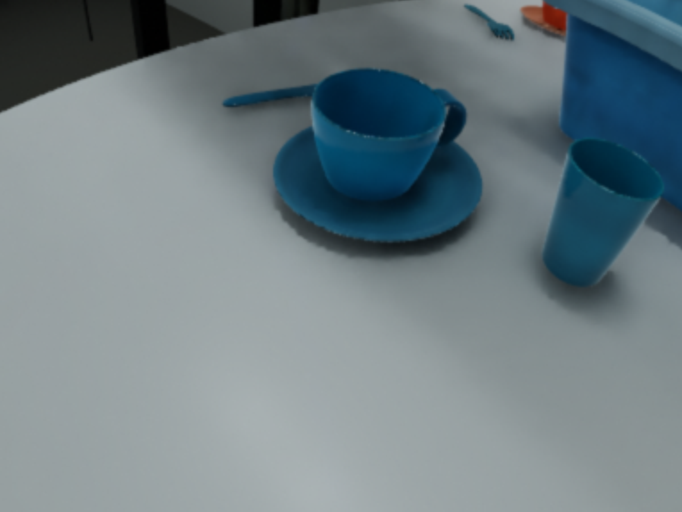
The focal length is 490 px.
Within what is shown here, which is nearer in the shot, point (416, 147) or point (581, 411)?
point (581, 411)

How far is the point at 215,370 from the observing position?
0.161m

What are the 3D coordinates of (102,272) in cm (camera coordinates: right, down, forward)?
(-9.9, 0.6, 19.0)

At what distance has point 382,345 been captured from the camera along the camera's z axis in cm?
17.1

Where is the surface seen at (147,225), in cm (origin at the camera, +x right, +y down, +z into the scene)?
(-8.7, -1.4, 21.0)

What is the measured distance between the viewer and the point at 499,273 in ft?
0.649

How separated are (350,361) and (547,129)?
215 mm

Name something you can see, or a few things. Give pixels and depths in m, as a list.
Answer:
- blue cup (573, 248): 0.180 m
- blue saucer (452, 191): 0.229 m
- blue mug (361, 129): 0.242 m

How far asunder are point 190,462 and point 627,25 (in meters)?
0.264

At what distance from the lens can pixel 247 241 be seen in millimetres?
205

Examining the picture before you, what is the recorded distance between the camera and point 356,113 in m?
0.236

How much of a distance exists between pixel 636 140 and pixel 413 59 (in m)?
0.182

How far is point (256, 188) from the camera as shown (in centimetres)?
23.2

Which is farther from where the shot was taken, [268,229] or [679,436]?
[268,229]

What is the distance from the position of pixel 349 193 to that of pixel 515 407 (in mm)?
117

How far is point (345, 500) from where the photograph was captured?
5.15 inches

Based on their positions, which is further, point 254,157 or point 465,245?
point 254,157

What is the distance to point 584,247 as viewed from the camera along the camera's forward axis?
176mm
